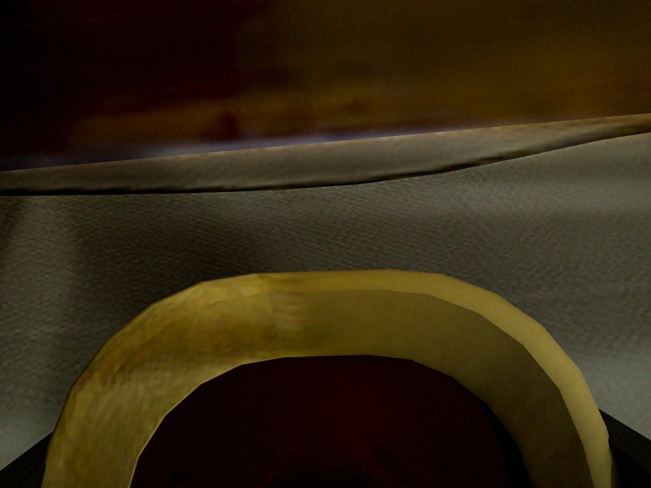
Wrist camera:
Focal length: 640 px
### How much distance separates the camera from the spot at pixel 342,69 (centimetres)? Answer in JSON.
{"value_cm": 22.2}

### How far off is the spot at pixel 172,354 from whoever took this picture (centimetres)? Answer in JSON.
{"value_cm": 10.3}

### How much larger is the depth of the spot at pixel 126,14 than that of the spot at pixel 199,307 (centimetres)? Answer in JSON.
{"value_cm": 9.7}

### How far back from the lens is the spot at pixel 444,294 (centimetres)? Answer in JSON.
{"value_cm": 10.0}

